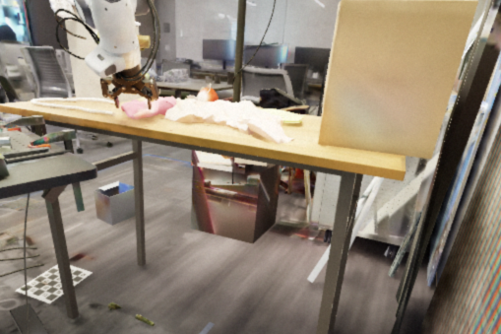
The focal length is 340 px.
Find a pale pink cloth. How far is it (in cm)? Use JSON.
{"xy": [191, 111], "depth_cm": 97.0}
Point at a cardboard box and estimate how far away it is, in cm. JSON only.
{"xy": [394, 91], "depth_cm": 74.3}
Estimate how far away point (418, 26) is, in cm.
68.6
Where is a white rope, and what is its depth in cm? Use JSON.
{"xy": [102, 112], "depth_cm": 99.6}
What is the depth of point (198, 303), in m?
1.59
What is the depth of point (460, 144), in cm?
101.5
